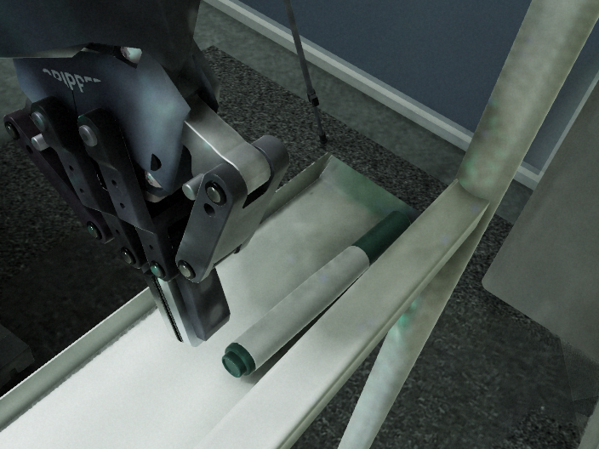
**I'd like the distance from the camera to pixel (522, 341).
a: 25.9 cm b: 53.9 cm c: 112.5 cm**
c

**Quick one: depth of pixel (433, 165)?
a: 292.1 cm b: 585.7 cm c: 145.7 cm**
c

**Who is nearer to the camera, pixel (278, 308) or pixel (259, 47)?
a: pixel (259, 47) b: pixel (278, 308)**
b

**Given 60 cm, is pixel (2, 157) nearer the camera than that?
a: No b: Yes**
a

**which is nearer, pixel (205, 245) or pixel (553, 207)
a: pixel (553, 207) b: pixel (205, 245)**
b

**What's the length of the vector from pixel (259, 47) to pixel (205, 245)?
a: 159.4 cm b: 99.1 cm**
a

